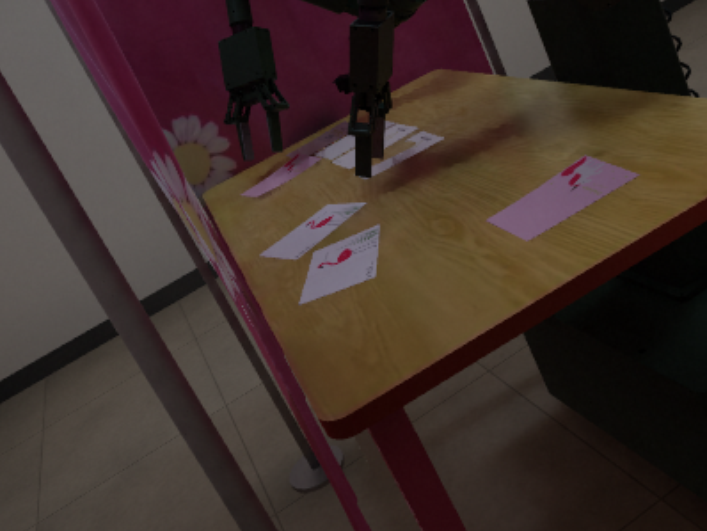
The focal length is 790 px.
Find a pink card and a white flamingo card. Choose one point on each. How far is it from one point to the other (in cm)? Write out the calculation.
Pink card: at (572, 185), depth: about 84.9 cm
White flamingo card: at (334, 258), depth: about 96.3 cm
Offset in the image plane: about 27.4 cm
Depth offset = 96.3 - 84.9 = 11.4 cm
Total distance = sqrt(offset in the image plane^2 + depth offset^2) = sqrt(27.4^2 + 11.4^2) = 29.7 cm
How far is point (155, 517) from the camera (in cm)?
197.9
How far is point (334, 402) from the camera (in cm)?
67.3
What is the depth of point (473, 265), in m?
0.789
